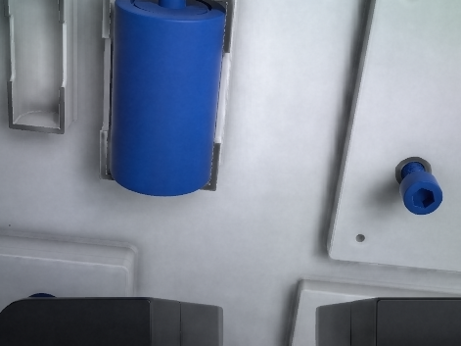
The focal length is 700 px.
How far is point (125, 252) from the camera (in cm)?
26.2
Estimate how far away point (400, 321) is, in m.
0.127
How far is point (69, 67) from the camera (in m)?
0.229
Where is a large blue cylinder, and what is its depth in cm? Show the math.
Location: (149, 70)
Edges: (112, 90), (218, 99)
Apparent size = √((218 - 112)² + (99 - 90)²) = 106 px
True size ≈ 3.2 cm
Depth = focal length × true size / apparent size = 700 × 3.2 / 106 = 21.1 cm
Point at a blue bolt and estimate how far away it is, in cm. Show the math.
Location: (416, 181)
Edges: (401, 195), (437, 180)
Apparent size = √((437 - 401)² + (195 - 180)²) = 39 px
True size ≈ 1.2 cm
Depth = focal length × true size / apparent size = 700 × 1.2 / 39 = 21.5 cm
